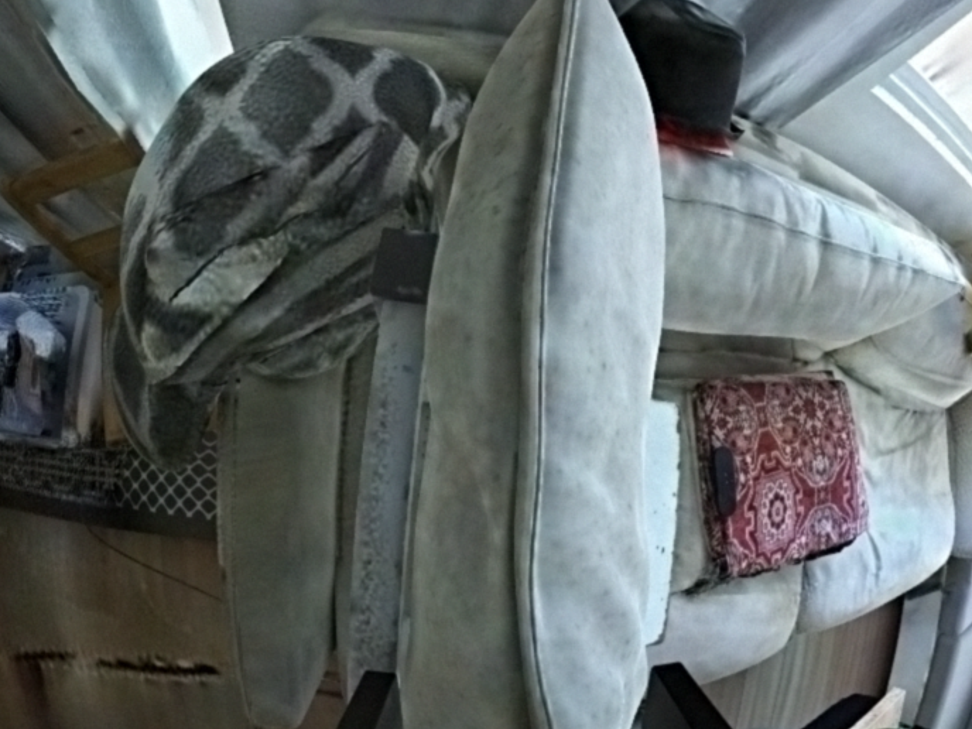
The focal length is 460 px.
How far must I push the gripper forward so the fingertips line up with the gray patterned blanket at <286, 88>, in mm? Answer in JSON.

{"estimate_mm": 209}

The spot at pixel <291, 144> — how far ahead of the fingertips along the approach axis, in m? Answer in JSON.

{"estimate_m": 0.23}

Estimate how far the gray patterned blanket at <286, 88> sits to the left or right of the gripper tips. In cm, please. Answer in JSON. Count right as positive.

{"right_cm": -19}

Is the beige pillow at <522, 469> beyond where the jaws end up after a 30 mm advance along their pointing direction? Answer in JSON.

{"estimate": false}

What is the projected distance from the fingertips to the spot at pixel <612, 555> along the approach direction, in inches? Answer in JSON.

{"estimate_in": 2}

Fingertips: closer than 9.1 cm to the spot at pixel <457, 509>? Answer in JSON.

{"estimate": true}

